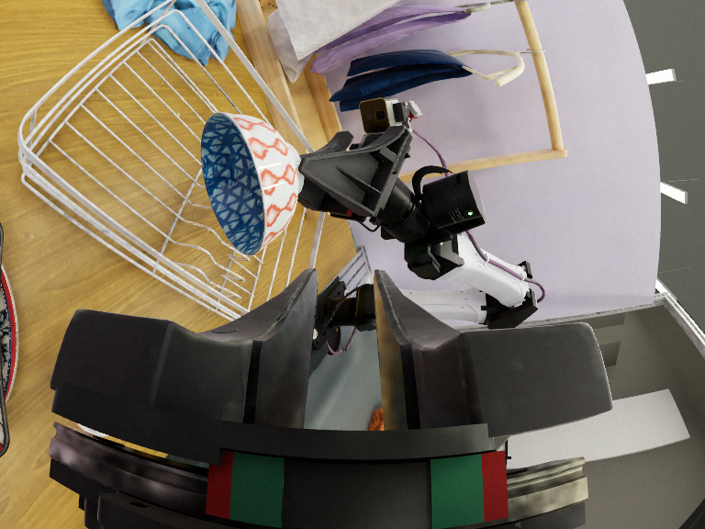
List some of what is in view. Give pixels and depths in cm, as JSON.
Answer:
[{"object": "white wire dish rack", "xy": [33, 160], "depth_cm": 13.7}, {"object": "cream hanger", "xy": [515, 71], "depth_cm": 37.2}, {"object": "purple cloth", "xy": [408, 13], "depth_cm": 42.6}, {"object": "dark blue cloth", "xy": [433, 70], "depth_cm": 52.4}]

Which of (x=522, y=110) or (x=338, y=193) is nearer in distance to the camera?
(x=338, y=193)

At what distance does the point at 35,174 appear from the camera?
15.8cm

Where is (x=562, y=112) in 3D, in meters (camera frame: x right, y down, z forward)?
(0.529, -0.383, 0.623)

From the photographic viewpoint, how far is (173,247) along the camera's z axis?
378 millimetres

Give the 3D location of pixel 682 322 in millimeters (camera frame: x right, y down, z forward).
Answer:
(952, 168, 558)

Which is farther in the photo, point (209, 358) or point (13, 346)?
point (13, 346)

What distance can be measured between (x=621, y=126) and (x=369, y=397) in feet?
3.40

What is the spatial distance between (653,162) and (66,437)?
3.449 ft

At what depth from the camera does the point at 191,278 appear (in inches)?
10.83

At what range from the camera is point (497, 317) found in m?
0.54

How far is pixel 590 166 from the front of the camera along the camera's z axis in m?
0.65

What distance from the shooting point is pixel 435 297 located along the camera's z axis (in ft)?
1.97

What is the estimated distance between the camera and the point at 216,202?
28.0 cm

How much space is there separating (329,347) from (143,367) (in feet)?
2.31

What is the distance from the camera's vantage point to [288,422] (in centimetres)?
9.1

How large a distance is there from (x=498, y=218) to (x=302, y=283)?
80.1 centimetres

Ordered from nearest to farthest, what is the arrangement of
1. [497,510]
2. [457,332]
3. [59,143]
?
[497,510] < [457,332] < [59,143]
